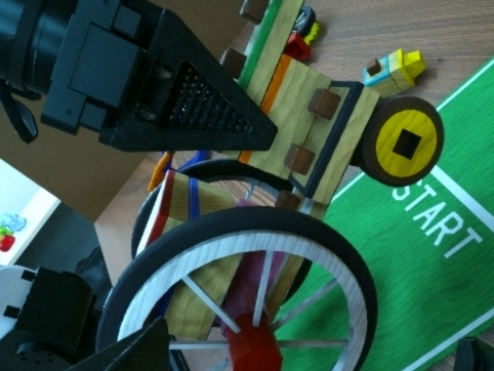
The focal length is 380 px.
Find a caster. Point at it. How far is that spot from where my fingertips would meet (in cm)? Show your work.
Where the fingertips would meet: at (312, 350), depth ≈ 9.1 cm
Caster: at (416, 156), depth ≈ 21.7 cm
Forward = object depth - fingertip depth = 21.7 - 9.1 = 12.6 cm
Right of the fingertips ≈ 6.5 cm
Down from the fingertips ≈ -6.3 cm
Total distance = sqrt(forward^2 + right^2 + down^2) = sqrt(12.6^2 + 6.5^2 + (-6.3)^2) = 15.5 cm
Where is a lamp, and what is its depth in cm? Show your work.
Location: (406, 68)
Opposite edges: (391, 76), (423, 58)
Apparent size = sqrt((423 - 391)^2 + (76 - 58)^2) = 37 px
True size ≈ 3.8 cm
Depth = focal length * true size / apparent size = 380 * 3.8 / 37 = 39.0 cm
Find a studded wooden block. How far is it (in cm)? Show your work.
Location: (354, 104)
Opposite edges: (300, 192), (353, 81)
Apparent size = sqrt((353 - 300)^2 + (192 - 81)^2) = 123 px
True size ≈ 6.3 cm
Depth = focal length * true size / apparent size = 380 * 6.3 / 123 = 19.5 cm
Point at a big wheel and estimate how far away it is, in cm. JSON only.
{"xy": [154, 262], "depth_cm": 17.0}
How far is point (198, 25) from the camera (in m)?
0.865
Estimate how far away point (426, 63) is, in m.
0.427
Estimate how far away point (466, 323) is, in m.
0.259
